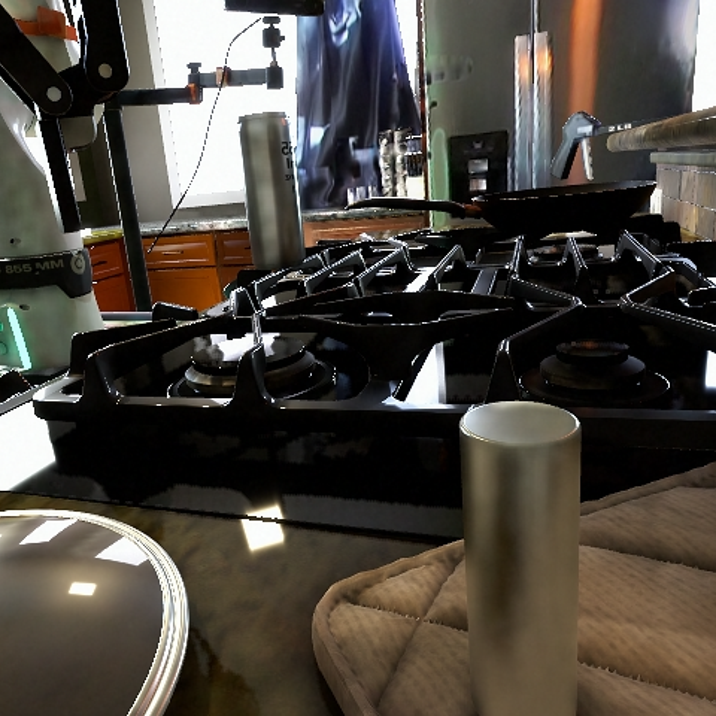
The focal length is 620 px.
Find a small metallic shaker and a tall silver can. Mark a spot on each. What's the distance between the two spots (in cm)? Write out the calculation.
Small metallic shaker: at (510, 451), depth ≈ 12.2 cm
Tall silver can: at (275, 234), depth ≈ 62.7 cm
Difference in the image plane ≈ 15.6 cm
Depth difference = 62.7 − 12.2 = 50.5 cm
Distance = √(difference in the image plane² + depth difference²) = √(15.6² + 50.5²) = 52.9 cm
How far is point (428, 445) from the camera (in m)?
0.320
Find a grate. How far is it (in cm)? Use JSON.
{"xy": [382, 412], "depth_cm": 30.4}
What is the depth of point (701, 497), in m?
0.222
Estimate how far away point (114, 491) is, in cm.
30.8
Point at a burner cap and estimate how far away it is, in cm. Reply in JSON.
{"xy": [595, 352], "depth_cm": 35.4}
